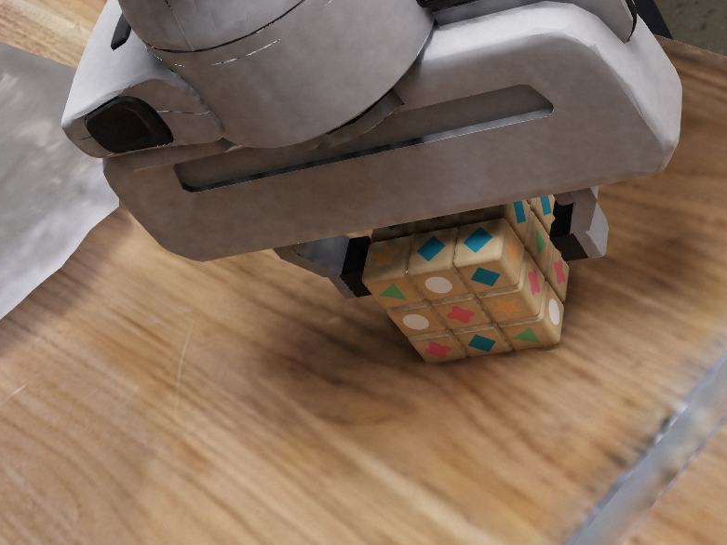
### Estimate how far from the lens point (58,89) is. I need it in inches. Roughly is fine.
35

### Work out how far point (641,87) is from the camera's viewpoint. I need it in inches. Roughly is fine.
20

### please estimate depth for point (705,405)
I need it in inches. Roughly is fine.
22

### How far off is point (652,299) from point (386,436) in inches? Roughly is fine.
4

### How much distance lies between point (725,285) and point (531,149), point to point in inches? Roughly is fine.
4

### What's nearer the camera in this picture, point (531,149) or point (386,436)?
point (531,149)

